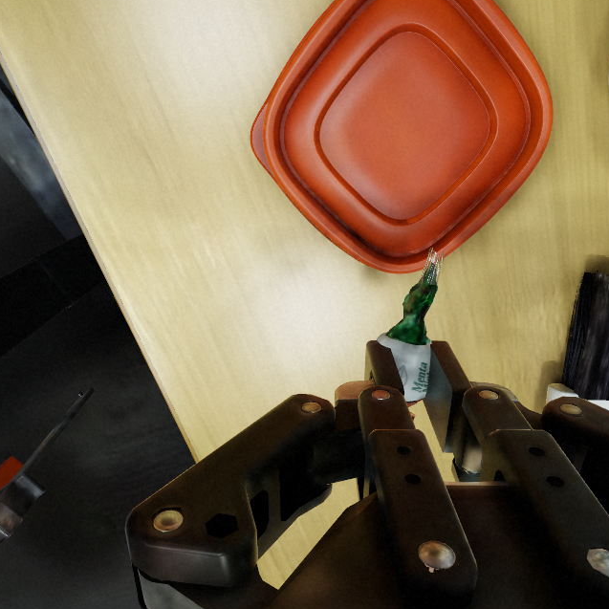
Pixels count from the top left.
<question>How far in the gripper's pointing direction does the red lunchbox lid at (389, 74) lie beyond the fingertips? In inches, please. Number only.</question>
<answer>3.4</answer>
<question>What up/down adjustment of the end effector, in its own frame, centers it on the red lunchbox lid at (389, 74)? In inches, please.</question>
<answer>3.8 up</answer>
